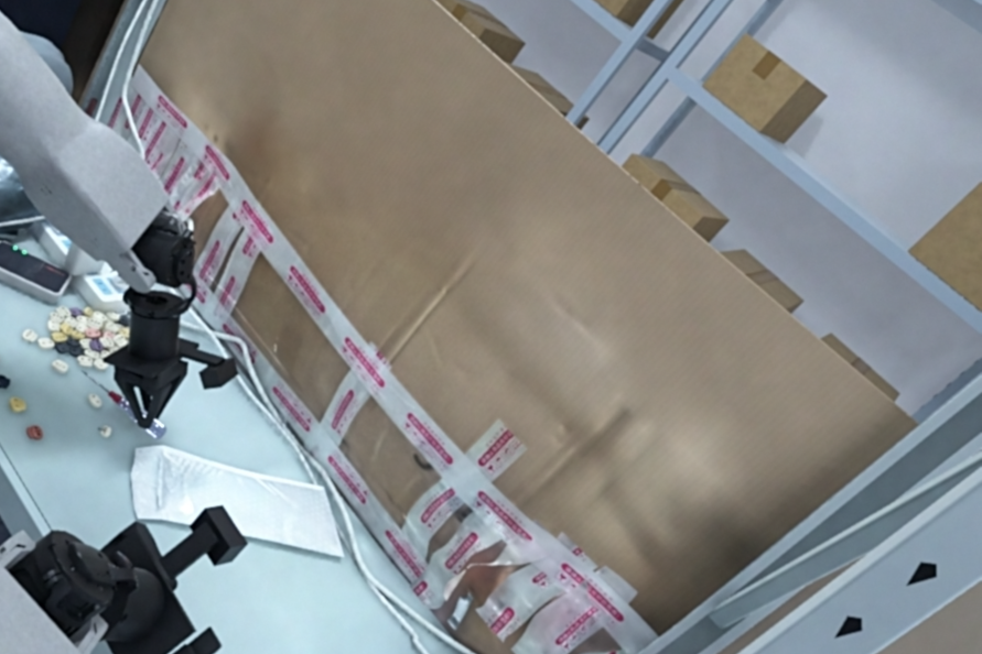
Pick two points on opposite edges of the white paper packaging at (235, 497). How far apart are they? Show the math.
True span ≈ 26.8 cm
Endpoints: (131, 478), (332, 516)
Apparent span = √((332 - 131)² + (516 - 478)²) = 205 px
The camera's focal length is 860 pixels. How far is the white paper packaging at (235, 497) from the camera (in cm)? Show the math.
Distance = focal length · true span / apparent span = 860 · 26.8 / 205 = 112.4 cm
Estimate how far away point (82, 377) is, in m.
1.10
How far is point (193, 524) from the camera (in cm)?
71.9
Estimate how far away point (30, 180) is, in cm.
88.2
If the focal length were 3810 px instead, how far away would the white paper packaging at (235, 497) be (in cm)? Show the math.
Distance = focal length · true span / apparent span = 3810 · 26.8 / 205 = 498.1 cm
